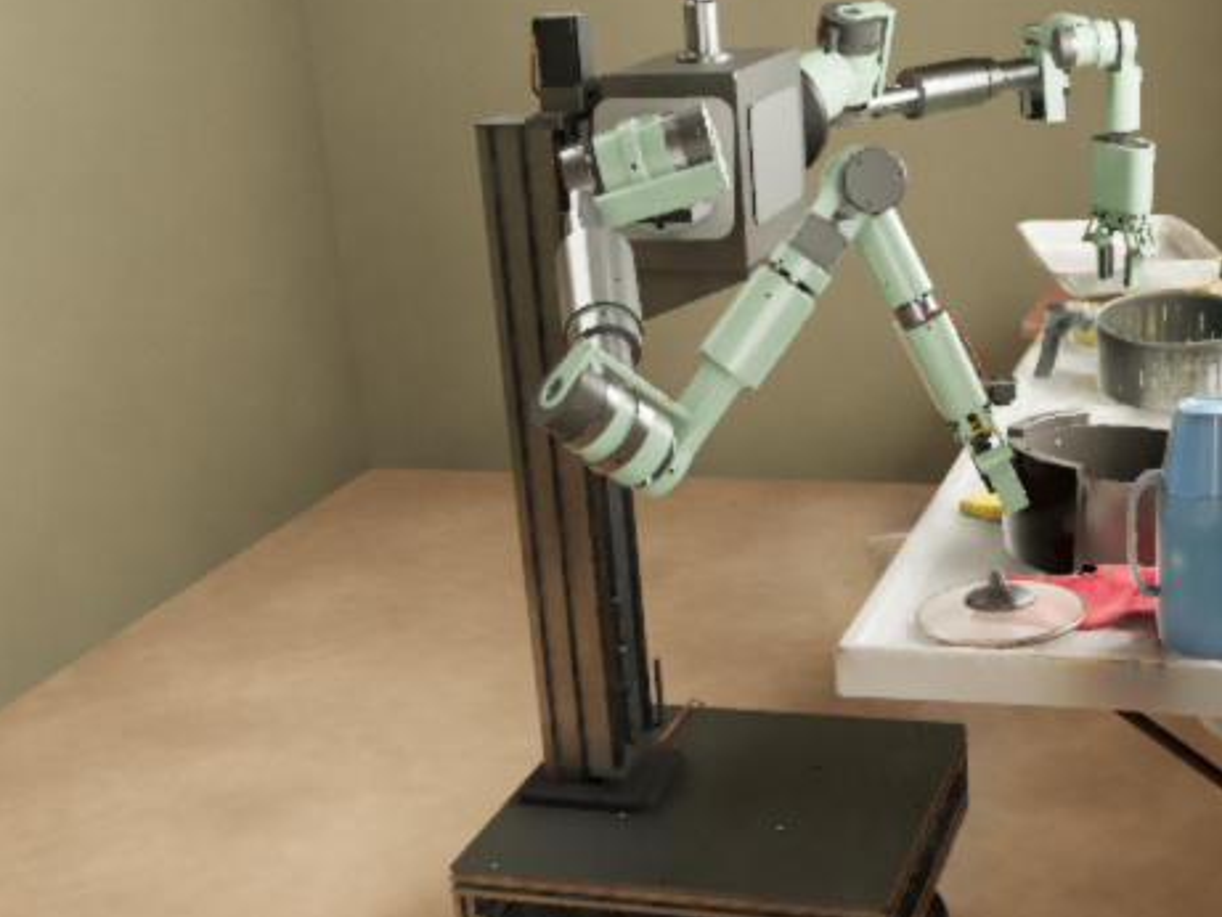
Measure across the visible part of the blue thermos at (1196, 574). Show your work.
Physical span ≈ 16.0 cm
Edge pixels: (1193, 657), (1199, 495)
Span in pixels = sqrt((1199 - 1193)^2 + (657 - 495)^2) = 162 px
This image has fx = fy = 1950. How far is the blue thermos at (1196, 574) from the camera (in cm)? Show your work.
Depth = focal length * physical span / span in pixels = 1950 * 16.0 / 162 = 192.6 cm
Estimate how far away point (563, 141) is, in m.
2.351
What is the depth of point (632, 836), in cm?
256.2
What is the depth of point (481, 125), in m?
2.389
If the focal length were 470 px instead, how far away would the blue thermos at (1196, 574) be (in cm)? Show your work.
Depth = focal length * physical span / span in pixels = 470 * 16.0 / 162 = 46.4 cm
